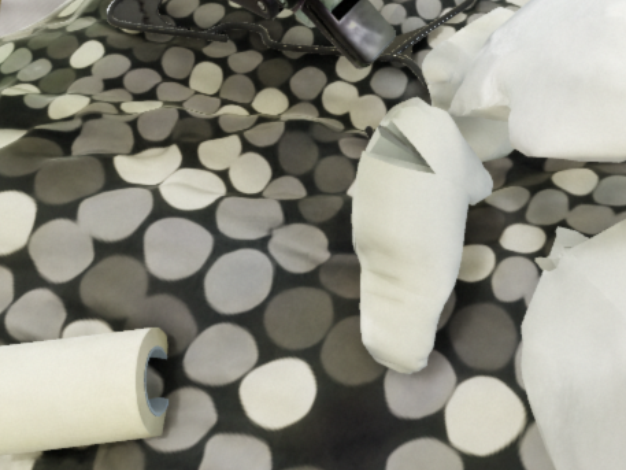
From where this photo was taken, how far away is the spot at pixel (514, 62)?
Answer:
About 21.7 cm.
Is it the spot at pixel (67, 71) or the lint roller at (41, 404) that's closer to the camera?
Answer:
The lint roller at (41, 404) sits closer.
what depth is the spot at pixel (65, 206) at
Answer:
The spot at pixel (65, 206) sits about 35.0 cm away.
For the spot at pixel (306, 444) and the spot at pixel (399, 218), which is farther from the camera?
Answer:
I think the spot at pixel (306, 444).
